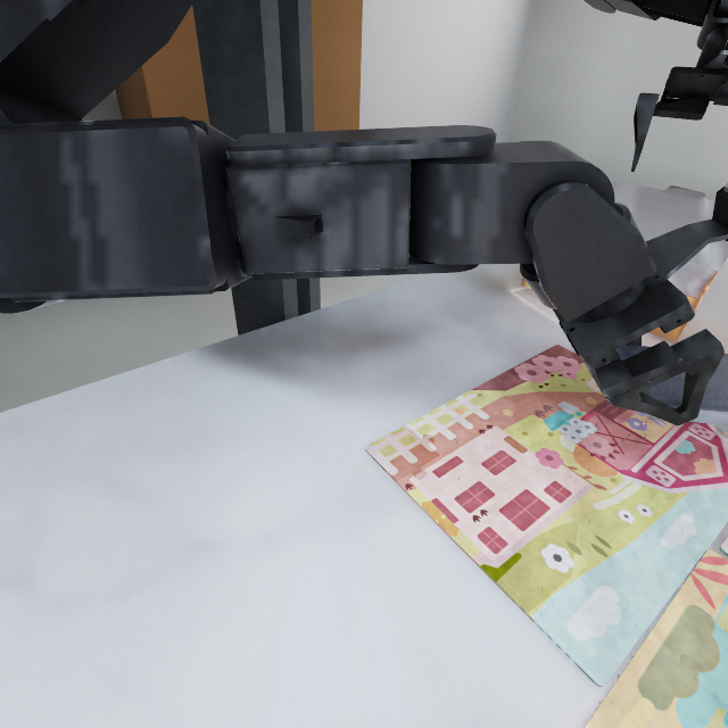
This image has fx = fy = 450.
From where this photo was taken, how far away is the point at (234,503)? Answer in a sentence.
Answer:
The camera is 14.0 inches from the point at (234,503).
What is the true 3D distance from the point at (228,257) to the point at (234,503)? Tell me briefly.
Answer:
7.9 inches or so.
Let me know the depth of the point at (228,257). Tell me briefly.
Answer:
Around 9.9 inches.
In this picture, how far from the camera is the point at (105,199)? Tell me briefly.
Answer:
Close to 8.6 inches.
what depth is the point at (667,115) at
Answer in a sentence.
Answer:
It's 21.4 inches away.
